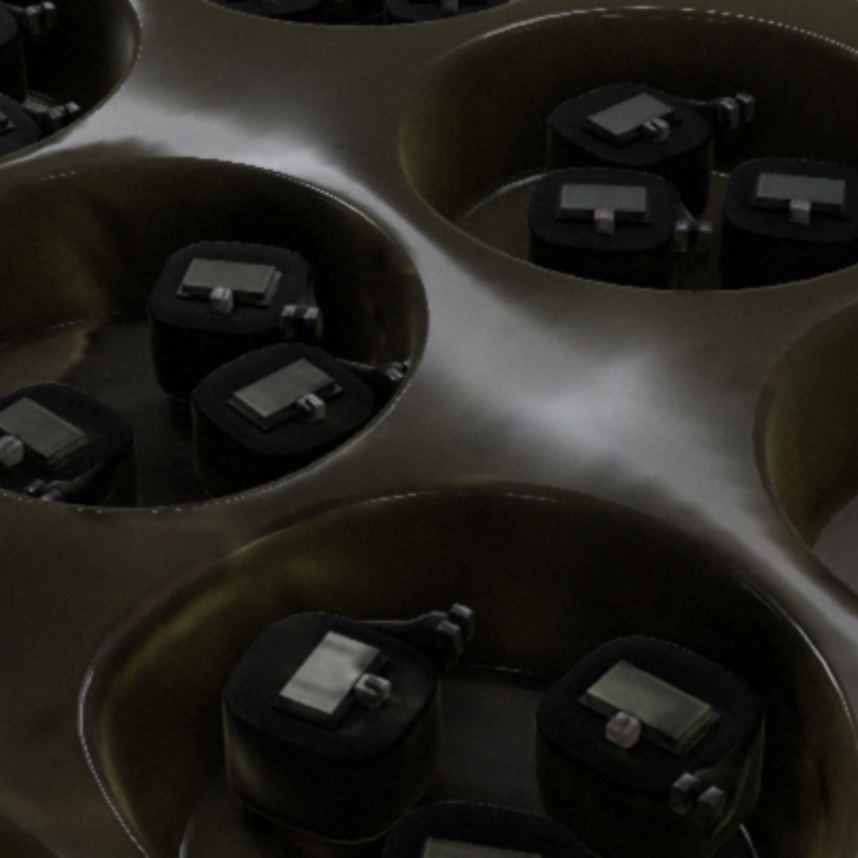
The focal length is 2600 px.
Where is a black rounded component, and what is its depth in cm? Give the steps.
Position in the image: (331, 731)
Endpoints: (345, 619), (358, 842)
Apparent size = sqrt((358 - 345)**2 + (842 - 619)**2) = 223 px
True size ~ 3.4 cm
Distance = focal length * true size / apparent size = 2600 * 3.4 / 223 = 39.6 cm
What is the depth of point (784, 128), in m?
0.536
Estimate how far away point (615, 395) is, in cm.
42.9
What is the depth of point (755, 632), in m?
0.388
